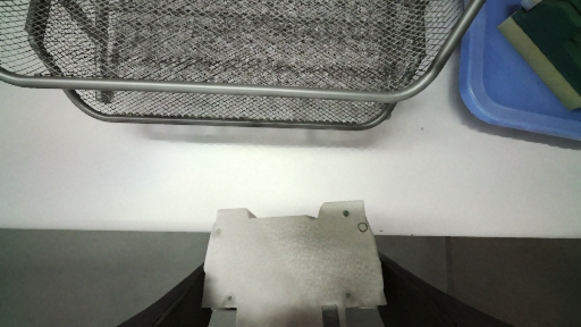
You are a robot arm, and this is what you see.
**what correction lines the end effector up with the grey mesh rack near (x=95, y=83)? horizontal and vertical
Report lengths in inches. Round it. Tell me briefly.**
4 inches to the left and 4 inches up should do it.

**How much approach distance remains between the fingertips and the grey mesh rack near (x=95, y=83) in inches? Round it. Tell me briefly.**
Something like 1 inch.

